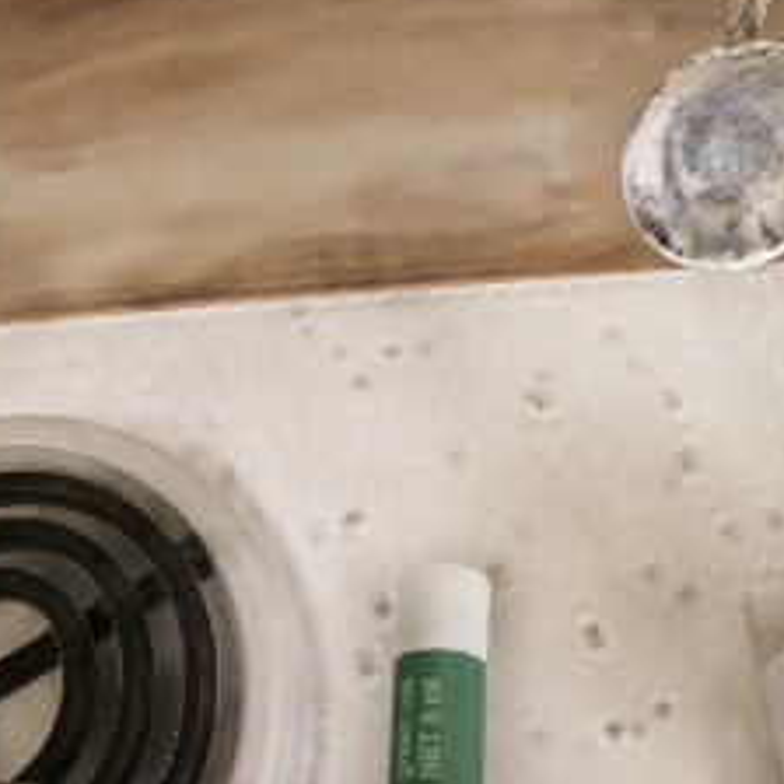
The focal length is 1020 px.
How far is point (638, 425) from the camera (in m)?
0.219
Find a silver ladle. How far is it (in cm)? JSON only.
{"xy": [768, 134], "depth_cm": 16.1}
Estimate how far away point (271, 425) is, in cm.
21.9
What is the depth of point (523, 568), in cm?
19.9
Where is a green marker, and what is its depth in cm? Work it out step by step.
Location: (449, 631)
Edges: (388, 768), (485, 772)
Size in pixels = sqrt((485 - 388)^2 + (772 - 768)^2) = 97 px
Real size ≈ 1.6 cm
Depth = focal length * real size / size in pixels = 1020 * 1.6 / 97 = 16.8 cm
